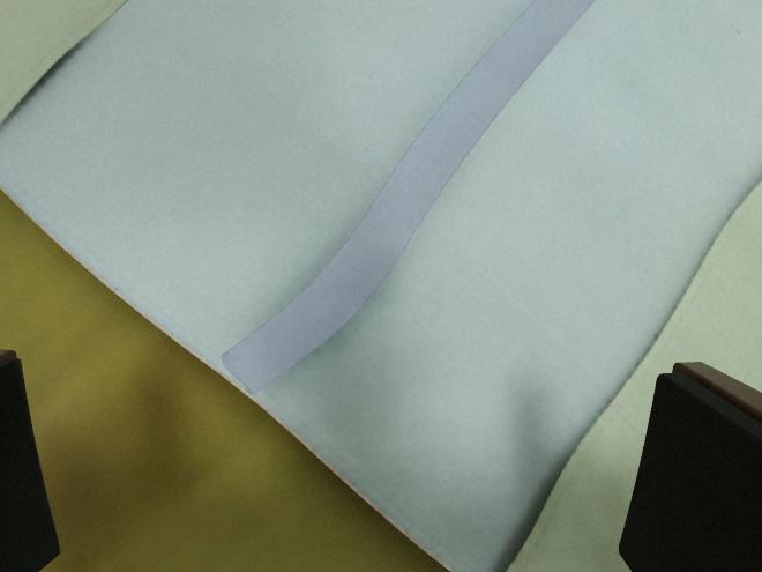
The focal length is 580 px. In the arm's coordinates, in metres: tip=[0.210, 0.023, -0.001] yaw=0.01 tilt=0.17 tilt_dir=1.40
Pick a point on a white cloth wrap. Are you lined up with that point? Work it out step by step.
White cloth wrap: at (456, 223)
Going straight down, the gripper lands at: (333, 382)
Gap right in the picture ≈ 0.026 m
Gap up in the picture ≈ 0.034 m
Picture right, in the arm's axes = (cos(yaw), sin(yaw)) = (cos(0.01), sin(0.01)) = (1.000, 0.010)
Picture up, in the arm's axes = (-sin(yaw), cos(yaw)) = (-0.010, 1.000)
Move = gap right × picture right + gap up × picture up = 0.026 × (1.000, 0.010) + 0.034 × (-0.010, 1.000) = (0.026, 0.034) m
Goal = tip + move = (0.210, 0.023) + (0.026, 0.034) = (0.236, 0.057) m
Length of the move = √(0.026² + 0.034²) = 0.043 m
Lined up (within 0.02 m)? 0.043 ≥ 0.02, so no
